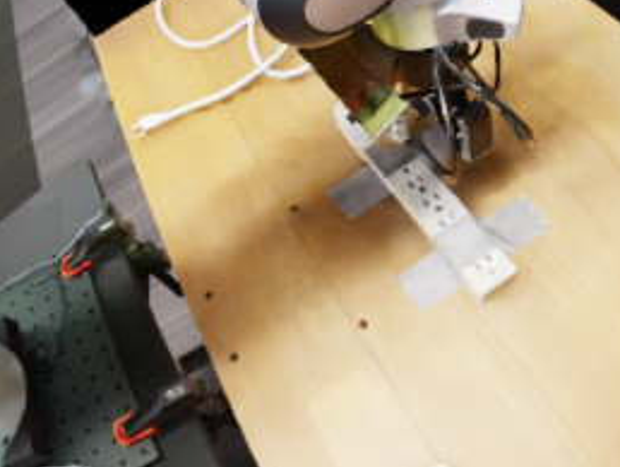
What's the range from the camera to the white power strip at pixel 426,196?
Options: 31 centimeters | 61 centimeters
61 centimeters
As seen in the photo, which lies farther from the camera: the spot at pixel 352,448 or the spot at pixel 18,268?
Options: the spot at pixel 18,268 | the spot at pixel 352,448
the spot at pixel 18,268
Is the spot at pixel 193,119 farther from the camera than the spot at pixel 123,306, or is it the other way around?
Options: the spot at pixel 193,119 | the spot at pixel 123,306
the spot at pixel 193,119
